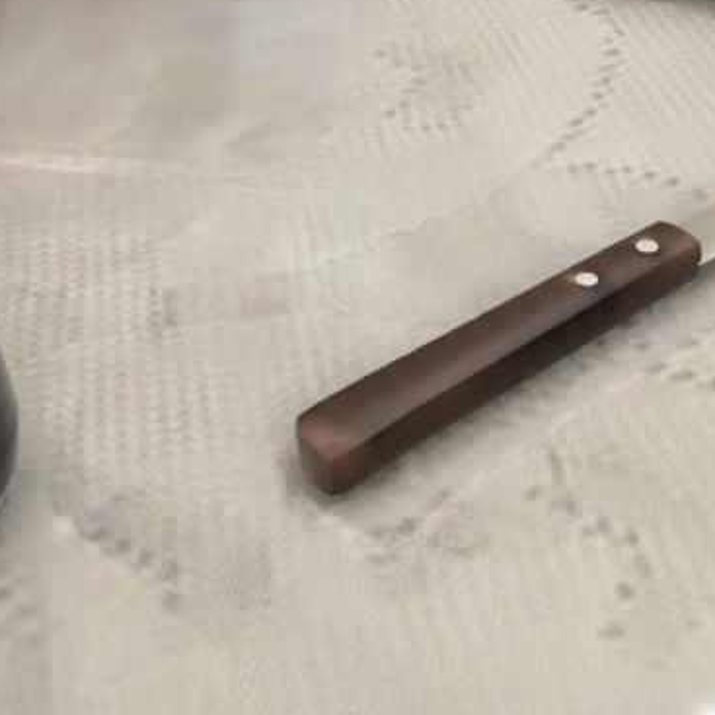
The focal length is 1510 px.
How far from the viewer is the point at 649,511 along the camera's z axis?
28.0 cm

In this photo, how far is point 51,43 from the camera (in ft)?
1.455

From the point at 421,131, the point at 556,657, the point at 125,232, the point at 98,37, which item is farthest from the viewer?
the point at 98,37

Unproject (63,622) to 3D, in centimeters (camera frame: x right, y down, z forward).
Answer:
(-5.1, 4.6, 26.5)

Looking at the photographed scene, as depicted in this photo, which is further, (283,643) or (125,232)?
(125,232)

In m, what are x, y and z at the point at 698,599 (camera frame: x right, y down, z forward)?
(0.058, 0.041, 0.263)

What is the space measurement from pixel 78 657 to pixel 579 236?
157mm

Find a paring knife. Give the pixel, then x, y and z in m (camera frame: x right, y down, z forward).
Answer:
(394, 427), at (0.007, 0.013, 0.286)

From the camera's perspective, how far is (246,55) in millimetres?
432

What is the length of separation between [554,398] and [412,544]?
5.0 cm

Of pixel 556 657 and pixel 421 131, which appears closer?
pixel 556 657

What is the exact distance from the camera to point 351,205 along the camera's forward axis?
366 millimetres

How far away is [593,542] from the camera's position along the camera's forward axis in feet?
0.901

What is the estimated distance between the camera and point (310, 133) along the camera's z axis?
0.395 meters

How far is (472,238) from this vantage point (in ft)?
1.158

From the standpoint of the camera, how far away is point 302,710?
0.248 meters

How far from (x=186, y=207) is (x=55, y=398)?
0.075m
